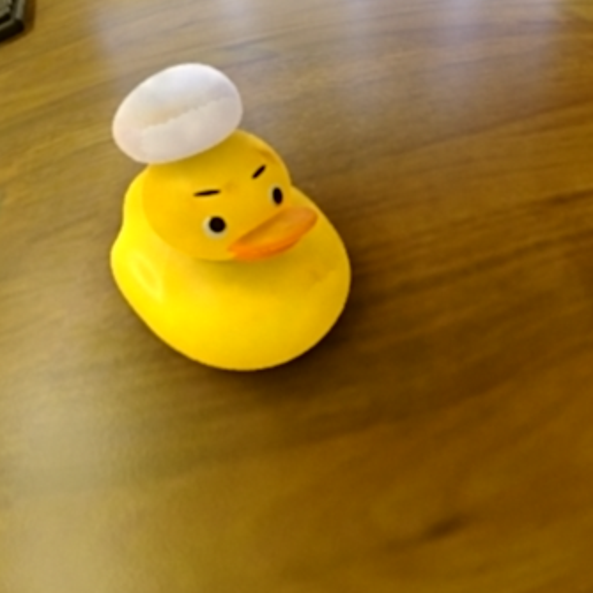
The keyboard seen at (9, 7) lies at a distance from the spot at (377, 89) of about 9.9 inches.
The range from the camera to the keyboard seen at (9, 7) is 9.0 inches.
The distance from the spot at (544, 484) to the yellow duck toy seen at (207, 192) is 3.7 inches.
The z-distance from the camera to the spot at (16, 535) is 3.5 inches.
